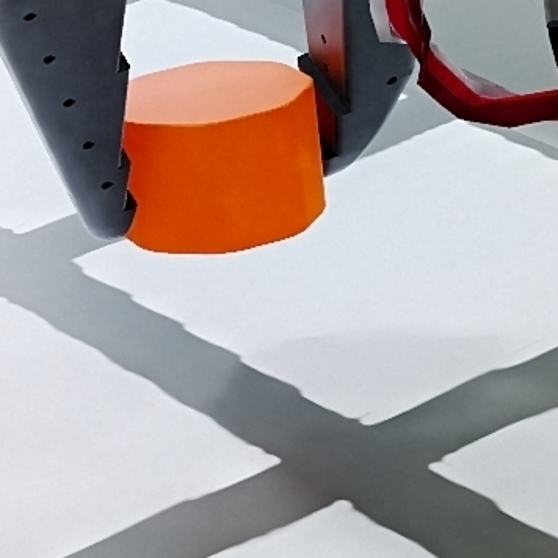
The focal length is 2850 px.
Depth-wise, of the round orange token located at column 224, row 123 and the surface at column 529, row 253, the nearer is the round orange token located at column 224, row 123.
Comparing how far the surface at column 140, row 525 and the surface at column 502, row 171 are from the camera, the farther is the surface at column 502, row 171.
From where the picture was taken, the surface at column 2, row 318 is about 0.462 m away.
Going straight from the round orange token located at column 224, row 123 to the surface at column 502, row 171 covers 0.109 m.
The distance from the camera to the surface at column 309, row 527 is 0.394 m.
